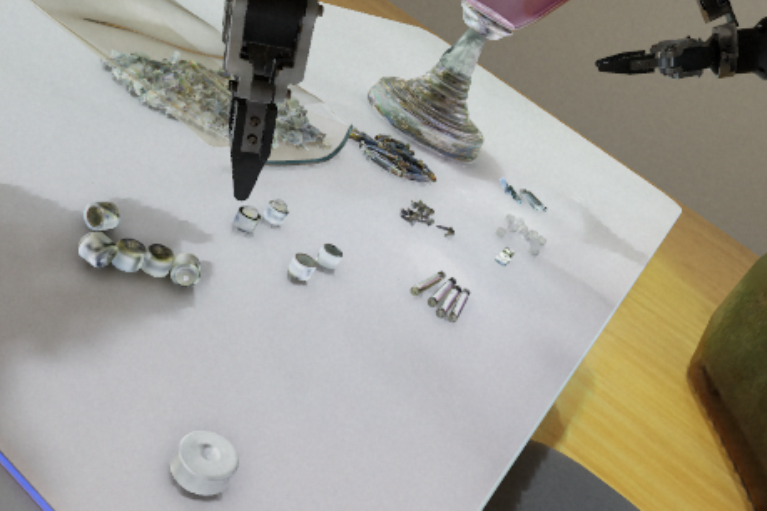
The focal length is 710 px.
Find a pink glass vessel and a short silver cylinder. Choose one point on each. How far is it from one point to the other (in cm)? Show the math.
Pink glass vessel: at (428, 96), depth ≈ 83.7 cm
Short silver cylinder: at (161, 261), depth ≈ 36.1 cm
Offset across the image ≈ 23.6 cm
Depth offset = 83.7 - 36.1 = 47.6 cm
Total distance = √(offset across the image² + depth offset²) = √(23.6² + 47.6²) = 53.1 cm
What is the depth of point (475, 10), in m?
0.798
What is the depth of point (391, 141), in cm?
72.5
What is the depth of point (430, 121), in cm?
81.4
